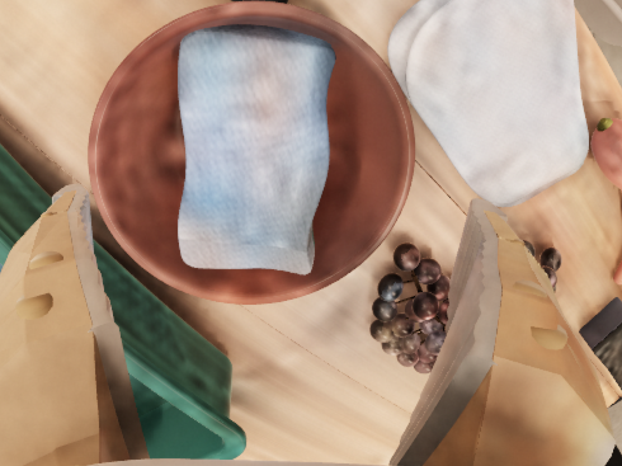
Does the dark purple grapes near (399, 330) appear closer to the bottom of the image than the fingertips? yes
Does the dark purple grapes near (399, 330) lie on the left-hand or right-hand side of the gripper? right
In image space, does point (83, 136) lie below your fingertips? no
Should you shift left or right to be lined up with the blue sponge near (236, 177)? left
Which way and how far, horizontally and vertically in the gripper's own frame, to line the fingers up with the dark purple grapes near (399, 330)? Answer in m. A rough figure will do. 0.09 m to the right / 0.15 m down
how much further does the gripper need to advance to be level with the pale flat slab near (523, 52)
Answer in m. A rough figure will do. approx. 0.11 m
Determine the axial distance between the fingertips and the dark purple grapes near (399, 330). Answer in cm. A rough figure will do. approx. 10 cm
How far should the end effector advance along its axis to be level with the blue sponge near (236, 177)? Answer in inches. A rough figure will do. approx. 2 in
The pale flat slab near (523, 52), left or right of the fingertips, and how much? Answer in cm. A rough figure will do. 14 cm to the right
